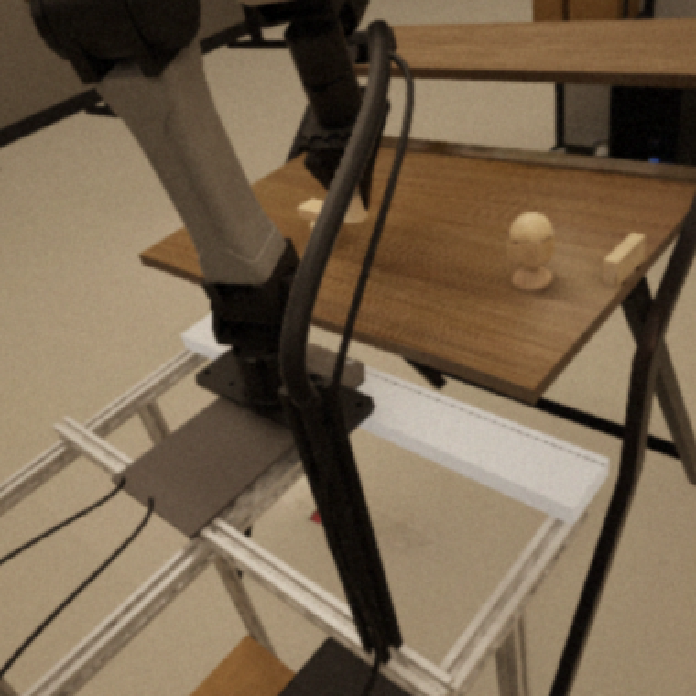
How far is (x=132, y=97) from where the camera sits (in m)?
0.47

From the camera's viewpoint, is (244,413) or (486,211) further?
(486,211)

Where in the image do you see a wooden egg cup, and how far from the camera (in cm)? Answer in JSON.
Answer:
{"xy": [532, 279], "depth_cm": 73.9}

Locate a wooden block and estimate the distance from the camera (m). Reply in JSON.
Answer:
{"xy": [634, 253], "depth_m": 0.724}

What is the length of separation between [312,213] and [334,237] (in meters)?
0.59

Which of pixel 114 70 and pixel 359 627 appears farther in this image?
pixel 114 70

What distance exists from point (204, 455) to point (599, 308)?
1.347ft

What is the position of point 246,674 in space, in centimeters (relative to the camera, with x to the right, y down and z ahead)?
(-15.5, 49.7, 103.8)

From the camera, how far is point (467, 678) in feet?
1.51

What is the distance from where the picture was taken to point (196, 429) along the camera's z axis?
0.68 meters

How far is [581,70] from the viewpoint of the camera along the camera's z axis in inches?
33.62

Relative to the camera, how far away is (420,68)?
39.18 inches

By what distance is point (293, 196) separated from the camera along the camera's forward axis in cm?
105.8

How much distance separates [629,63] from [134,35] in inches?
25.04

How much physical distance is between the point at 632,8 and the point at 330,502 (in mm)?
2259

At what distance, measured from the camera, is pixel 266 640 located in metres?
1.10

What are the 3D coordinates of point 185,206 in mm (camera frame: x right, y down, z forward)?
(-127, -111, 544)

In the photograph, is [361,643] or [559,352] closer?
[361,643]

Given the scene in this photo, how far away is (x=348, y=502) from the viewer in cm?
37.8
